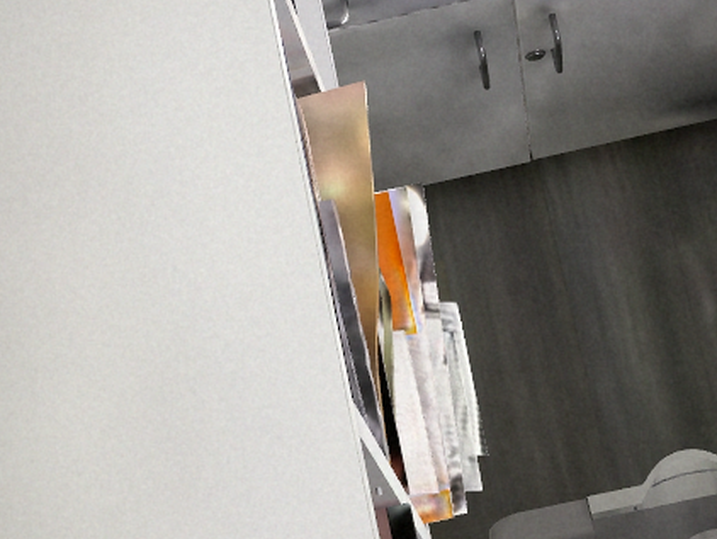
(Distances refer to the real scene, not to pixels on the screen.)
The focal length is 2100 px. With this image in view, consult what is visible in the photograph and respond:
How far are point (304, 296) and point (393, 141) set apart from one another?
64.70 inches

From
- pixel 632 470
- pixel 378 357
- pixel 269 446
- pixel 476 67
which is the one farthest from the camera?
pixel 632 470

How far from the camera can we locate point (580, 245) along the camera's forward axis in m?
2.774

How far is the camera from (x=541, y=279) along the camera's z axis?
108.98 inches

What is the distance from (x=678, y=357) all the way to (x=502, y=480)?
27.8 centimetres

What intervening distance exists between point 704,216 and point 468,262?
31.6 cm

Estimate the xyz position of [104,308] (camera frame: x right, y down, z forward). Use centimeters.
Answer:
(-11.3, 1.7, 93.0)

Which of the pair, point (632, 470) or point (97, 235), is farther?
point (632, 470)

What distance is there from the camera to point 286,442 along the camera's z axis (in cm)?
90.4

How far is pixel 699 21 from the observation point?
237.4 centimetres

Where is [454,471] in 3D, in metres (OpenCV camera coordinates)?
(0.059, 0.125, 1.293)

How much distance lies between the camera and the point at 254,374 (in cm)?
91.4

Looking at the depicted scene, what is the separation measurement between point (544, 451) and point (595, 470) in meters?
0.069

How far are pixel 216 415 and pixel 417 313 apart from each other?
422 millimetres

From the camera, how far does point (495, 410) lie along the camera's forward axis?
2730 mm

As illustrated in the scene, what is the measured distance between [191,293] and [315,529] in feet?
0.393

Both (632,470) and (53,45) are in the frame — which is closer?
(53,45)

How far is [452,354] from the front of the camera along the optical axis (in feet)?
4.336

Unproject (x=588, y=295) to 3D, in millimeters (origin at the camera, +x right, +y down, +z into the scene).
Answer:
(302, 33, 2755)

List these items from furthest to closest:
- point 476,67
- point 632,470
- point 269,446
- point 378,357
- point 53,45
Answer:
point 632,470
point 476,67
point 378,357
point 53,45
point 269,446

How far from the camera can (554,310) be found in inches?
108.47

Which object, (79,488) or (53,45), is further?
(53,45)

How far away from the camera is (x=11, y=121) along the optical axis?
96.0 centimetres
